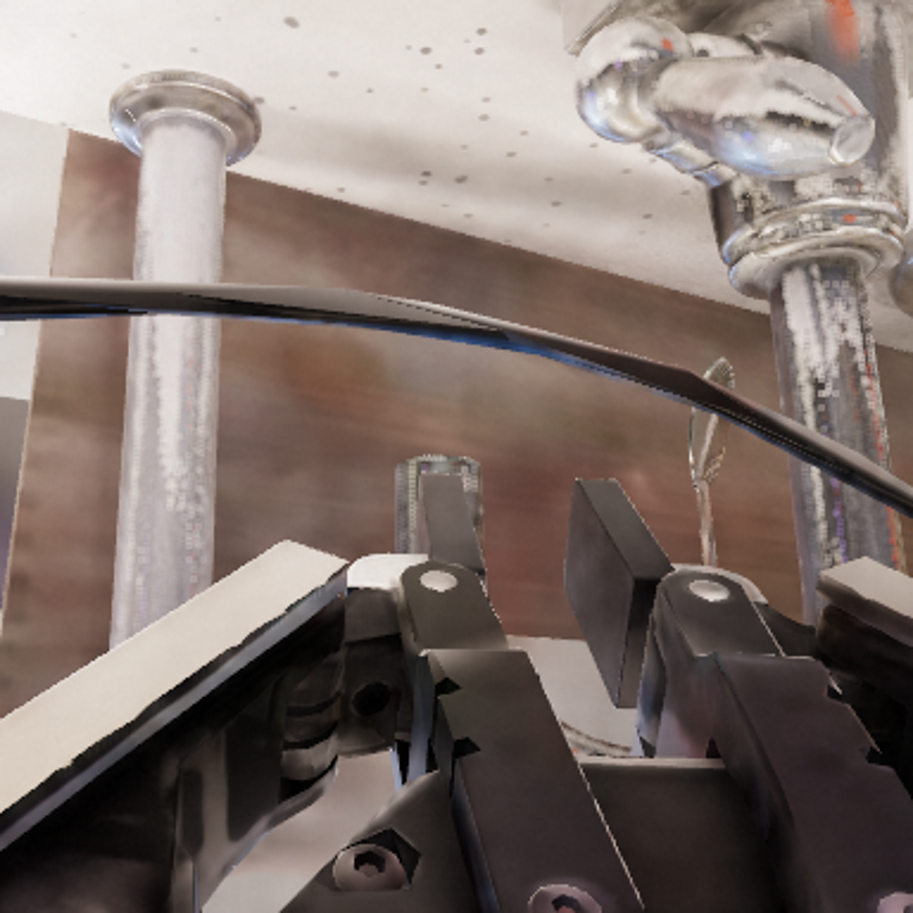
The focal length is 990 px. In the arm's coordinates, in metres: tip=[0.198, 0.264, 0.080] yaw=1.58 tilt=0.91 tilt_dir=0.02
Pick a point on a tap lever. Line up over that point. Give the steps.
Tap lever: at (633, 70)
Going straight down, the gripper lands: above the image
Offset right in the image ≈ 0.027 m
Offset up in the image ≈ -0.001 m
Image right, in the arm's axes = (cos(yaw), sin(yaw)) = (cos(1.58), sin(1.58)) = (-0.009, 1.000)
Image up, in the arm's axes = (-sin(yaw), cos(yaw)) = (-1.000, -0.009)
Move = offset right × image right + offset up × image up = 0.027 × (-0.009, 1.000) + (-0.001) × (-1.000, -0.009) = (0.001, 0.027) m
Goal = tip + move = (0.198, 0.264) + (0.001, 0.027) = (0.199, 0.291) m
Distance to move = √(0.001² + 0.027²) = 0.027 m
Lined up before the move (within 0.02 m)? 0.027 ≥ 0.02, so no
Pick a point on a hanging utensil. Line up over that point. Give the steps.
Hanging utensil: at (702, 464)
Going straight down, the gripper lands: above the image
Offset right in the image ≈ 0.081 m
Offset up in the image ≈ -0.128 m
Image right, in the arm's axes = (cos(yaw), sin(yaw)) = (cos(1.58), sin(1.58)) = (-0.009, 1.000)
Image up, in the arm's axes = (-sin(yaw), cos(yaw)) = (-1.000, -0.009)
Move = offset right × image right + offset up × image up = 0.081 × (-0.009, 1.000) + (-0.128) × (-1.000, -0.009) = (0.127, 0.082) m
Goal = tip + move = (0.198, 0.264) + (0.127, 0.082) = (0.325, 0.346) m
Distance to move = √(0.127² + 0.082²) = 0.151 m
Lined up before the move (within 0.02 m)? 0.151 ≥ 0.02, so no
